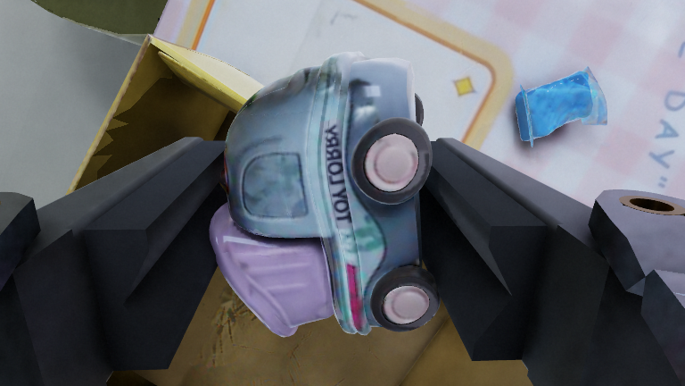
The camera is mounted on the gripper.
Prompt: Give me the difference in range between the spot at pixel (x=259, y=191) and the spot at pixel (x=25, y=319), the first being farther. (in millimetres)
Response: Approx. 38 millimetres.

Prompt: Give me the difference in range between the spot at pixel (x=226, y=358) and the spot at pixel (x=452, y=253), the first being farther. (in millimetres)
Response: Approx. 227 millimetres.

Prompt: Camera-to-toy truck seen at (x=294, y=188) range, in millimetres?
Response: Approx. 76 millimetres.

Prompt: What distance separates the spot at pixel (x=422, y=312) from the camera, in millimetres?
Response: Approx. 79 millimetres.

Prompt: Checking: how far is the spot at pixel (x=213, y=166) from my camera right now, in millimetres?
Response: Approx. 82 millimetres.

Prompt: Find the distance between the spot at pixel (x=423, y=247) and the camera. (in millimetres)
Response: Approx. 88 millimetres.

